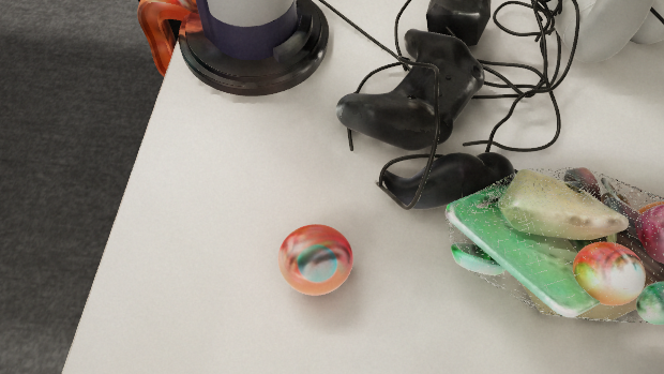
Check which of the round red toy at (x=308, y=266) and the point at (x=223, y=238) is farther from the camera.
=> The point at (x=223, y=238)
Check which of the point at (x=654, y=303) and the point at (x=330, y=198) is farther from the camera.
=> The point at (x=330, y=198)
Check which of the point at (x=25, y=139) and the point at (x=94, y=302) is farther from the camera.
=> The point at (x=25, y=139)
